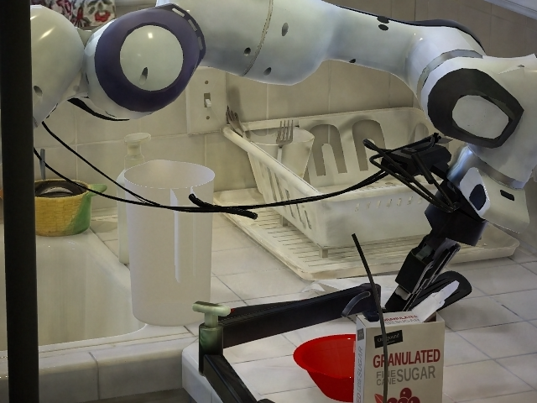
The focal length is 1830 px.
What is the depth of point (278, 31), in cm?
199.7
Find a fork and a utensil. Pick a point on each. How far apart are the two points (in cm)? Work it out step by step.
Fork: pixel (282, 142), depth ≈ 293.1 cm
Utensil: pixel (235, 125), depth ≈ 303.5 cm
Difference across the image ≈ 8.3 cm
Depth difference = 303.5 - 293.1 = 10.4 cm
Straight-line distance = √(difference across the image² + depth difference²) = √(8.3² + 10.4²) = 13.3 cm
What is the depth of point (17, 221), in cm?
164.5
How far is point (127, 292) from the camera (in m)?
2.651
